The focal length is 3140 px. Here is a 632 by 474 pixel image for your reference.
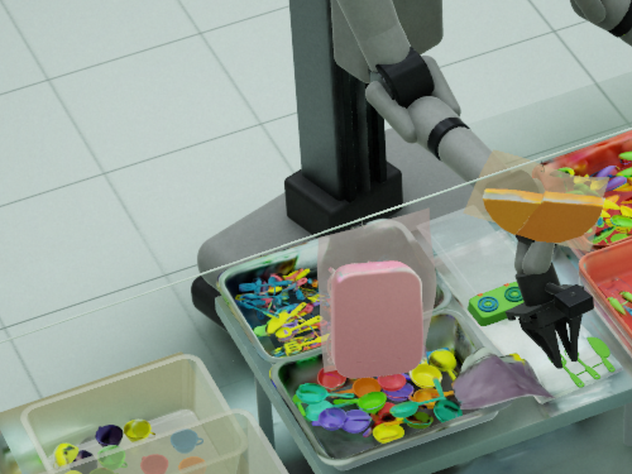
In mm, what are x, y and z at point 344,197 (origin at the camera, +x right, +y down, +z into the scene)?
(47, -64, 5155)

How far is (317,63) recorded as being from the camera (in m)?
4.992

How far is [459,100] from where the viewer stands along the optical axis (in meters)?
5.769

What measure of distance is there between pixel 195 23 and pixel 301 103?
0.930 meters

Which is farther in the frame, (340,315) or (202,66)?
(202,66)

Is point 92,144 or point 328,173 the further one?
point 92,144

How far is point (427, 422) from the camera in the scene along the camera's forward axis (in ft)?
14.496

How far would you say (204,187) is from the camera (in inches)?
221.45

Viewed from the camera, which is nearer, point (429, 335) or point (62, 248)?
point (429, 335)

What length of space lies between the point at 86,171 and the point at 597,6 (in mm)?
1223

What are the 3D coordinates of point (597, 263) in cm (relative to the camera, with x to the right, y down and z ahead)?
(40.9, 3.9, 456.6)

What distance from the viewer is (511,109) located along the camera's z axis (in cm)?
574.2

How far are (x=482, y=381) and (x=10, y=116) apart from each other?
1648mm

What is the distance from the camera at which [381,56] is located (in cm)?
454.1

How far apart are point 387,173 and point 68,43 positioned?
3.245ft

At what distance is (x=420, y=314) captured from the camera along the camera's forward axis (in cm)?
420.9

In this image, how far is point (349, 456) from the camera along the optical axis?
432.4 centimetres
